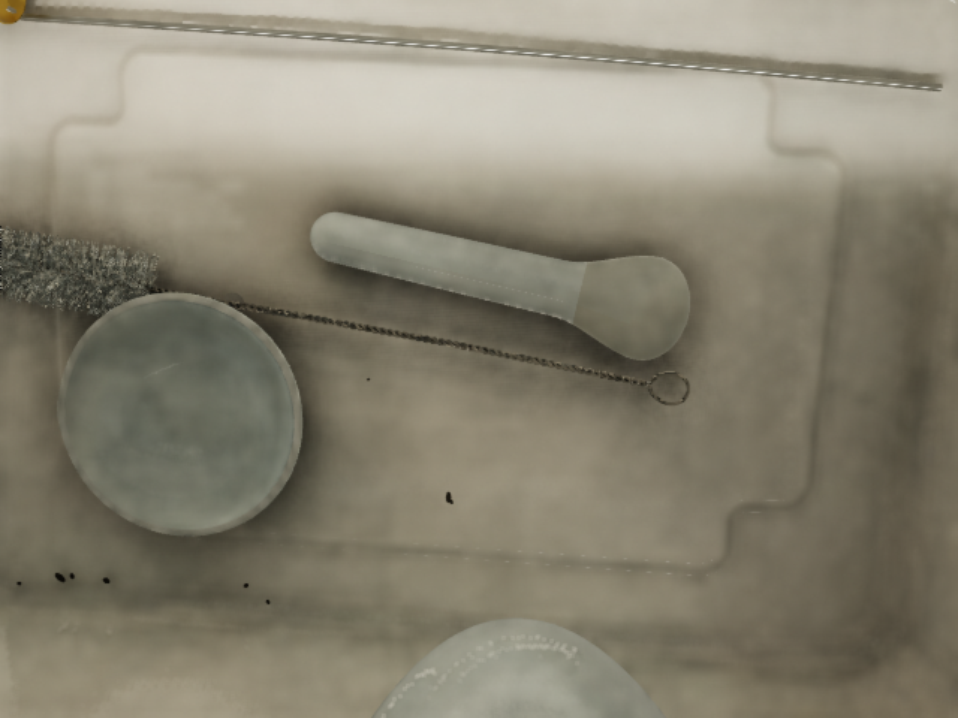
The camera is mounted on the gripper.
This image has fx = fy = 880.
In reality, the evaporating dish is 6.5 centimetres wide.
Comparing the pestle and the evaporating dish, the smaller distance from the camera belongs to the pestle.
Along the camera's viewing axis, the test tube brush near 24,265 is 24.2 centimetres out.
